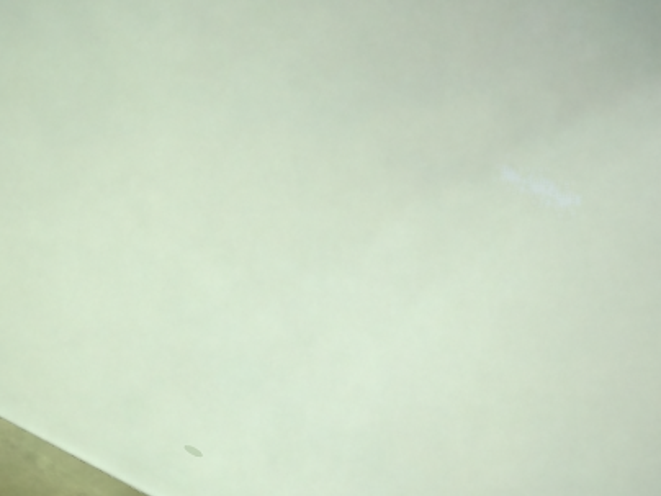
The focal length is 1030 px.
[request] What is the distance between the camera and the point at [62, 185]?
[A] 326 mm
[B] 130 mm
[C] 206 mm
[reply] [A] 326 mm
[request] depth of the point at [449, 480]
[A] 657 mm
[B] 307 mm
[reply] [B] 307 mm
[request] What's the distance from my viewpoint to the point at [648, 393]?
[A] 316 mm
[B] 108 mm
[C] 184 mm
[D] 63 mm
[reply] [A] 316 mm
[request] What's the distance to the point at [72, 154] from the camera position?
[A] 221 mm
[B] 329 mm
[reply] [B] 329 mm
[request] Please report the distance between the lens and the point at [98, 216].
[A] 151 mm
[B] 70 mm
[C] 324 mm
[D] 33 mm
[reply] [C] 324 mm
